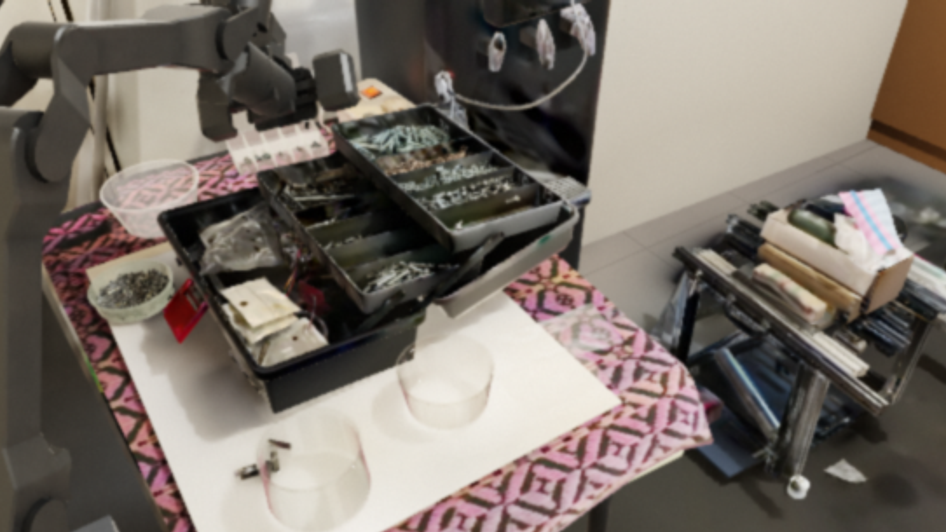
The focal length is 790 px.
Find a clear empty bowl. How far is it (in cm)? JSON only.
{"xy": [295, 454], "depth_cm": 72.3}
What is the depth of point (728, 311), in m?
1.523
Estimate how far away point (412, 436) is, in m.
0.741
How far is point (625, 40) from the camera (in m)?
1.898
